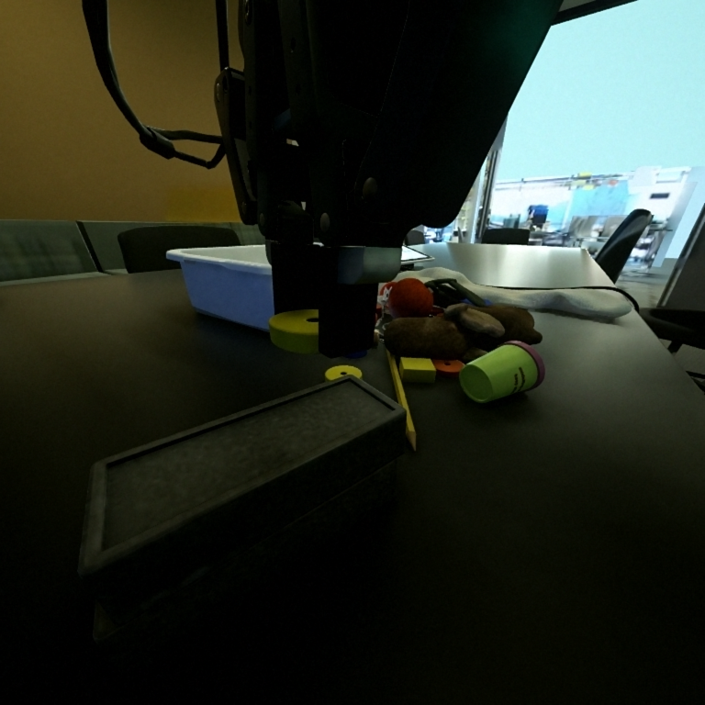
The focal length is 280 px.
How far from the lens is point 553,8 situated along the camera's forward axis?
5.1 centimetres

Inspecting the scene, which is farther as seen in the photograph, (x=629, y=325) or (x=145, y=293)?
(x=145, y=293)

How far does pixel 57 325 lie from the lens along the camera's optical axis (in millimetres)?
425

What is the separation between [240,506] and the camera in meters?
0.097

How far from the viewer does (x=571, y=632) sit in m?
0.108

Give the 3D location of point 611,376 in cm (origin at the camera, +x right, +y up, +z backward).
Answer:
(27.3, -2.6, -29.8)

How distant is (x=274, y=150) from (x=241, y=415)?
0.111 meters

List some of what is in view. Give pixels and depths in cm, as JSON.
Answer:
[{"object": "yellow block", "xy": [409, 374], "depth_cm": 27.6}, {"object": "yellow disc", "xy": [285, 335], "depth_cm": 10.2}, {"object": "chair", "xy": [611, 250], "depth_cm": 137.3}, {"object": "grey box", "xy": [319, 524], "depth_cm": 12.7}]

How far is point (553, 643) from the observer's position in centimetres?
10.5

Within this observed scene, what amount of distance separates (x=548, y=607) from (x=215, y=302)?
470mm

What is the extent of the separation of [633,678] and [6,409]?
0.409 metres

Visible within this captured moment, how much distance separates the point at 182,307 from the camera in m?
0.529

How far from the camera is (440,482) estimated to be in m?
0.171

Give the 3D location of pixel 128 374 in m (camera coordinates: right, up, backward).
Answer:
(-0.228, -0.023, -0.288)

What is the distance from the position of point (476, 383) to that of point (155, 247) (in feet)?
3.611

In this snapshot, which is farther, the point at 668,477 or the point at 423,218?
the point at 668,477

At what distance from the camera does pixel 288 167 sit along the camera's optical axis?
10.5 centimetres

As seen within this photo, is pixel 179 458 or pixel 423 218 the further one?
pixel 179 458
